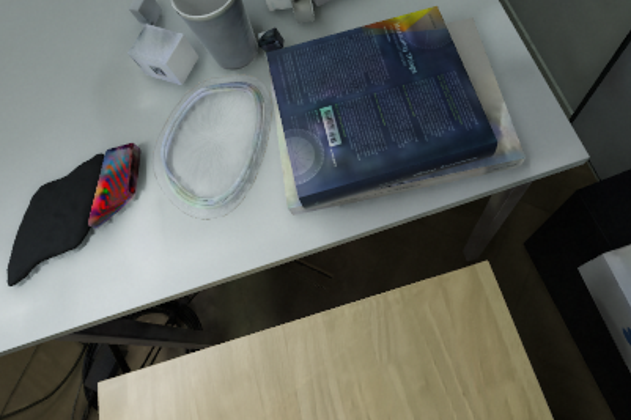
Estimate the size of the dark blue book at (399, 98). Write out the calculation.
Physical size ≈ 23.9 cm
Edge pixels: (283, 131), (470, 79)
Size in the image = √((470 − 283)² + (131 − 79)²) = 194 px
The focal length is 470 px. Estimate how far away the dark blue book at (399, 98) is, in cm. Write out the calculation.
Distance from the camera = focal length × physical size / size in the image = 470 × 23.9 / 194 = 57.9 cm
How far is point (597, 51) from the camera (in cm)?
115.1
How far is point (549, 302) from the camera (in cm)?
120.1
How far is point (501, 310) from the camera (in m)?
0.568
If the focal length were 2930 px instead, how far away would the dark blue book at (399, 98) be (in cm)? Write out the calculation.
Distance from the camera = focal length × physical size / size in the image = 2930 × 23.9 / 194 = 361.0 cm
